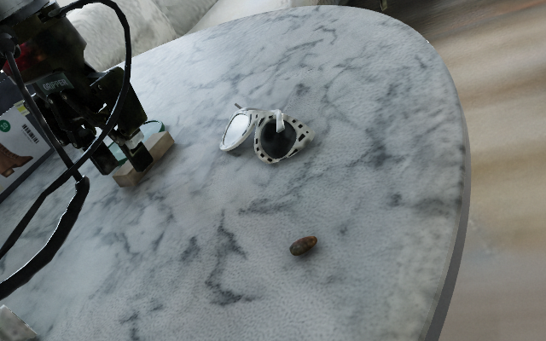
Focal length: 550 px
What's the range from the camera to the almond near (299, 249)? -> 35.4 centimeters.
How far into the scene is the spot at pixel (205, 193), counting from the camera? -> 48.6 centimeters.
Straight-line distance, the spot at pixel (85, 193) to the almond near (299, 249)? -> 14.8 centimeters.
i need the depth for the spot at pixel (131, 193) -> 55.7 centimeters.
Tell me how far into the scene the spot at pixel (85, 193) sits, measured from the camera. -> 37.3 centimeters.
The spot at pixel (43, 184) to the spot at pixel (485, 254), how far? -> 97.1 centimeters.
